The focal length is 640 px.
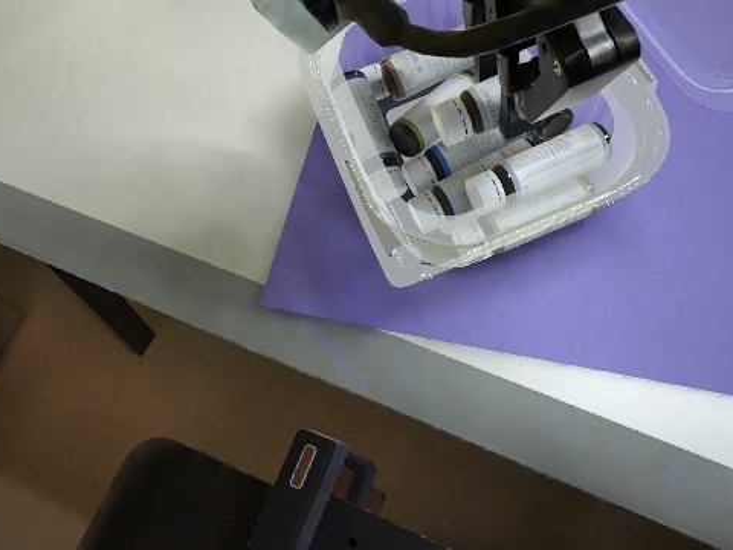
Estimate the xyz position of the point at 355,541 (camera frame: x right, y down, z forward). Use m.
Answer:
(-0.005, 0.119, 0.286)

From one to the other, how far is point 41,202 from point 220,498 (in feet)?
0.809

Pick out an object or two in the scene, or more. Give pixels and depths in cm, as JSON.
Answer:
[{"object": "bottle", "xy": [483, 112], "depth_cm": 31.0}]

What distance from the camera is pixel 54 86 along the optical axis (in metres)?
0.474

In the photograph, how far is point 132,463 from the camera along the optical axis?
0.335 meters

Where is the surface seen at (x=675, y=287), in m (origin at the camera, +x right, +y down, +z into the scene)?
(0.166, 0.007, 0.343)

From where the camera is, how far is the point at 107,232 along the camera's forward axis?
0.418 metres

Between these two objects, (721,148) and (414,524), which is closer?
(721,148)

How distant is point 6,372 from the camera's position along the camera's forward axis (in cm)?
120.2

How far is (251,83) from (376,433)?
0.730 meters

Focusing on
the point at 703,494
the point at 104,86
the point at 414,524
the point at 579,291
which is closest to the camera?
the point at 703,494

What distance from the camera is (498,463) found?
3.303 feet

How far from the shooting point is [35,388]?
1180 mm

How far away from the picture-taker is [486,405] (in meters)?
0.342

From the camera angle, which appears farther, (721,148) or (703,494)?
(721,148)

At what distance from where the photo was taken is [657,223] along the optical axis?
1.177 ft

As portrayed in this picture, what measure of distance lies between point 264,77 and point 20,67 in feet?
0.645

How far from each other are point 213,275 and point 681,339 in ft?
0.877
